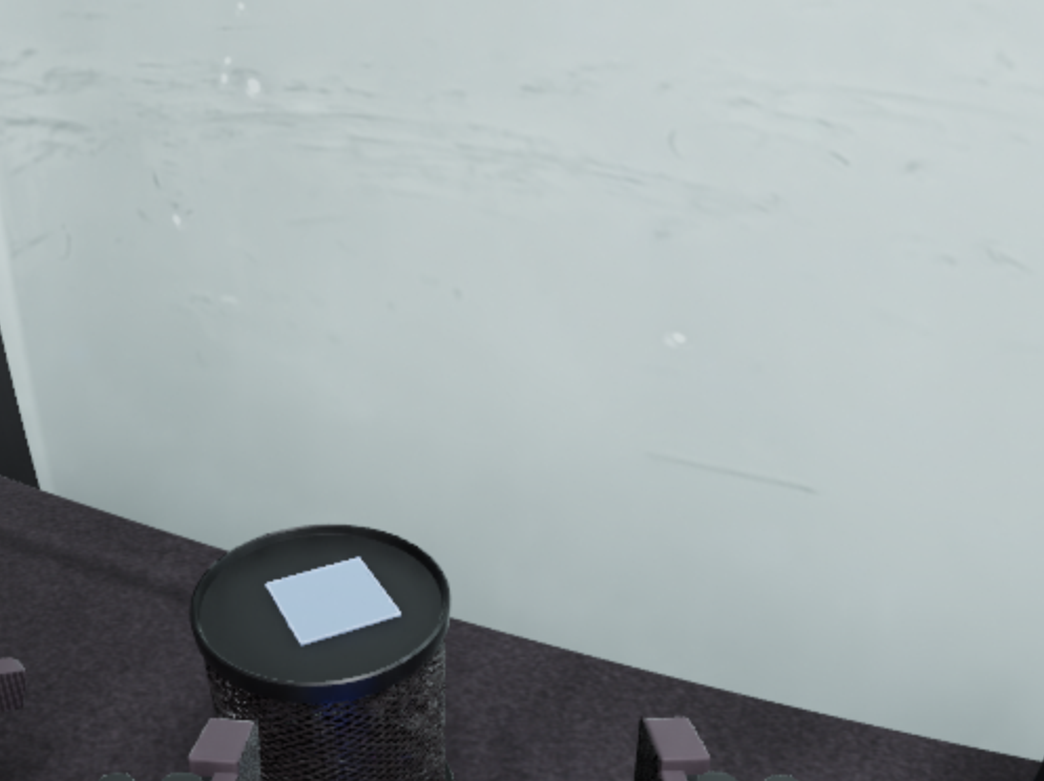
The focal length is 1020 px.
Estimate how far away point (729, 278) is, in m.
0.609
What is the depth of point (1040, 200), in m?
0.500
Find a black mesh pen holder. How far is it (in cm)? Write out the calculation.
Position in the image: (330, 582)
Opposite edges: (212, 701), (445, 687)
Size in the image = √((445 − 212)² + (701 − 687)²) = 233 px
Actual size ≈ 7.6 cm
Distance from the camera = focal length × actual size / size in the image = 1020 × 7.6 / 233 = 33.3 cm
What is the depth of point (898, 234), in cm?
54.9
